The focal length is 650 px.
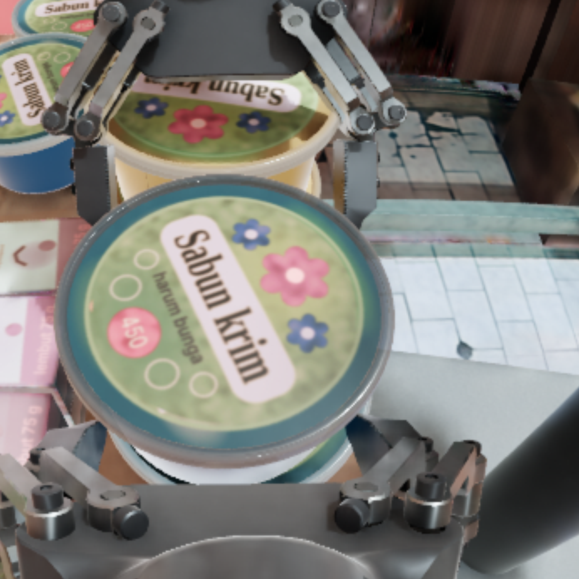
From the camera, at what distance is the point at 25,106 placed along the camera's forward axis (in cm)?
36.3

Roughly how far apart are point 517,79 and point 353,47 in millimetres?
1894

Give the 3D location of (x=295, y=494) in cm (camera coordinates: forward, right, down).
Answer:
(14.0, 0.2, 4.5)

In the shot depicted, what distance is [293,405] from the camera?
197 mm

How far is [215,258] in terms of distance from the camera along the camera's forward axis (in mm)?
227

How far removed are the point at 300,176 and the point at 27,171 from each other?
0.183 metres

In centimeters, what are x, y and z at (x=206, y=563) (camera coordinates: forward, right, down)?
(8.6, -1.1, 3.9)

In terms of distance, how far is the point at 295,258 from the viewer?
230mm

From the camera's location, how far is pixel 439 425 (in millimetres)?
947

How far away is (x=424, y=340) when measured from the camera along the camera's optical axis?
4.386 feet

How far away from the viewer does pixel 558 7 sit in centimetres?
159.5

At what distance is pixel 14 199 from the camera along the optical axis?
1.307ft

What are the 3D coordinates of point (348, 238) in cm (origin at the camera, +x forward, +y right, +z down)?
(23.7, 2.2, -1.9)

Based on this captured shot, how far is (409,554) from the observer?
4.48 inches
